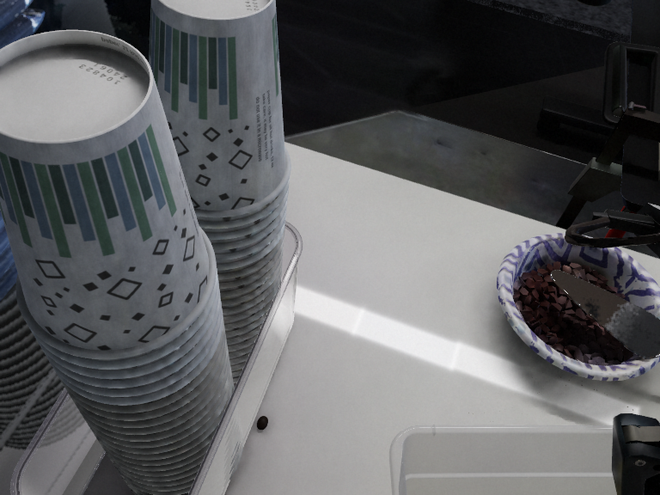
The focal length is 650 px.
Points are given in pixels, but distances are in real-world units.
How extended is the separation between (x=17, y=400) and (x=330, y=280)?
0.969 ft

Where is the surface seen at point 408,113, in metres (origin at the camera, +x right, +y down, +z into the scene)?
(0.251, -0.426, 2.083)

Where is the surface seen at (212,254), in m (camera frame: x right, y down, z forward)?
(-0.057, 0.004, 0.318)

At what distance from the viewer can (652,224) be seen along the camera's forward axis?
1.142ft

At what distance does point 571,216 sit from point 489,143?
105.8cm

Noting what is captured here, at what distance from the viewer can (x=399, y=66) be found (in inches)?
87.96

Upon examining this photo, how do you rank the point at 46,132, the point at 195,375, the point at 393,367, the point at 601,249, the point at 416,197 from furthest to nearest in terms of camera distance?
the point at 416,197 > the point at 601,249 > the point at 393,367 > the point at 195,375 > the point at 46,132

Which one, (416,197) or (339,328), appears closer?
(339,328)

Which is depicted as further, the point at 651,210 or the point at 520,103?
the point at 520,103

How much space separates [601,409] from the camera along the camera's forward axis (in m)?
0.538

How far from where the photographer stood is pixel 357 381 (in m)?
0.535

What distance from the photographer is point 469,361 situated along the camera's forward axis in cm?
55.5

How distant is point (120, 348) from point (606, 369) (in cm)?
39.1

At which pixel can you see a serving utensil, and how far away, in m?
[632, 329], 0.538 m

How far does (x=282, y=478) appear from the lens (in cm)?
48.1

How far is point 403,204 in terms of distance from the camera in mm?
662

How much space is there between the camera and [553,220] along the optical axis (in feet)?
6.065

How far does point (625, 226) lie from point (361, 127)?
171.5 cm
